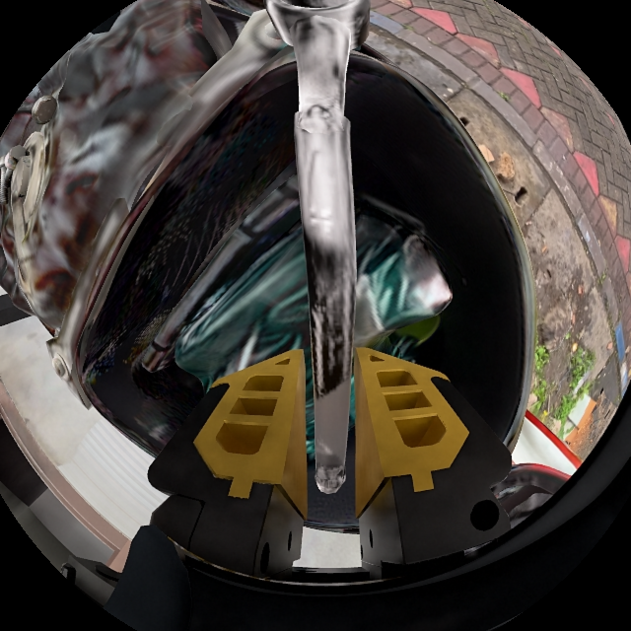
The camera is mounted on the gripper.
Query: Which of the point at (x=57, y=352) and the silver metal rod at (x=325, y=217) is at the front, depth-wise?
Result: The silver metal rod at (x=325, y=217).
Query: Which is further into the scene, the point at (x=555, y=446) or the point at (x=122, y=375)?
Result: The point at (x=555, y=446).
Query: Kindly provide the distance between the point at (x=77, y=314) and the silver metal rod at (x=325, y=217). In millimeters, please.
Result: Approximately 119 millimetres.
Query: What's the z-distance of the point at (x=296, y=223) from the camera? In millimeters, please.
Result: Approximately 113 millimetres.
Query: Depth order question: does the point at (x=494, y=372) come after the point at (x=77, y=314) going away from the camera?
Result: Yes.
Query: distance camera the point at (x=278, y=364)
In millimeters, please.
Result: Approximately 83 millimetres.
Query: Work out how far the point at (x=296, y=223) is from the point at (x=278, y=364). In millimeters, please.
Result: Approximately 67 millimetres.
